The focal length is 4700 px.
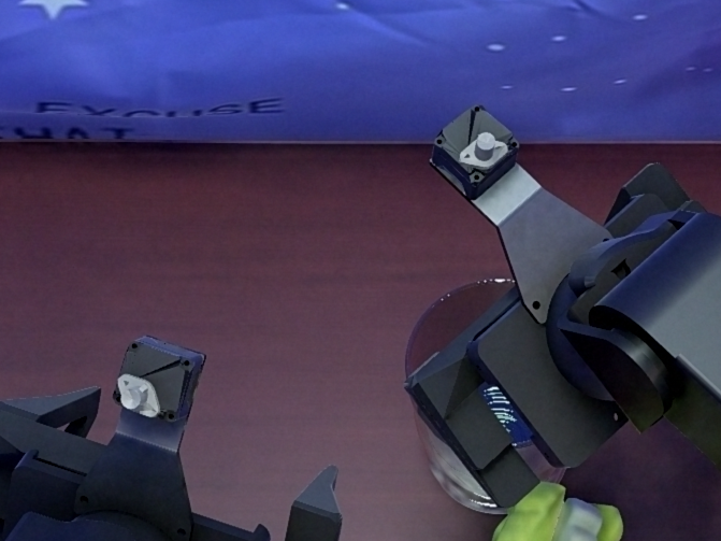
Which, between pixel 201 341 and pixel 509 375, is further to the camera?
pixel 201 341

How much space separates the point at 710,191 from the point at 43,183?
0.994ft

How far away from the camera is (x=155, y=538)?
5.866 ft

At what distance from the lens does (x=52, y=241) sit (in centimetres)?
212.3

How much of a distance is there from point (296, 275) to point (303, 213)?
0.105 feet

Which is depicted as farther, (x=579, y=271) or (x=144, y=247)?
(x=144, y=247)

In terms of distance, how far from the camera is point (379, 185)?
6.998 feet

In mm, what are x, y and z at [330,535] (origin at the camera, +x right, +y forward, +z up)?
(-12, 1808, -102)

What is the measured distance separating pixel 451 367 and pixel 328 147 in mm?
294

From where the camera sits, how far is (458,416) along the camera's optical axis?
187.7 cm

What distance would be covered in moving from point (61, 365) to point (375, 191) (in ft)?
0.539

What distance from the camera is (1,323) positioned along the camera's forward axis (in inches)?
82.87

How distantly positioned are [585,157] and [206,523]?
410 mm

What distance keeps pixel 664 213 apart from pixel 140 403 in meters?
0.240

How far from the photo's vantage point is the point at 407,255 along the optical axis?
2.116 metres

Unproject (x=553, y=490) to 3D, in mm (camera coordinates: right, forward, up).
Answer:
(82, 1998, -94)

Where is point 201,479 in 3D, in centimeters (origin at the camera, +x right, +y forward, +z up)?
(-7.0, 206.8, -9.2)

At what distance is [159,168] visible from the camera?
7.019 ft

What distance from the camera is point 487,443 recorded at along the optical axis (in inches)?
74.02

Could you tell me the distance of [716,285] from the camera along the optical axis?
177.7 centimetres
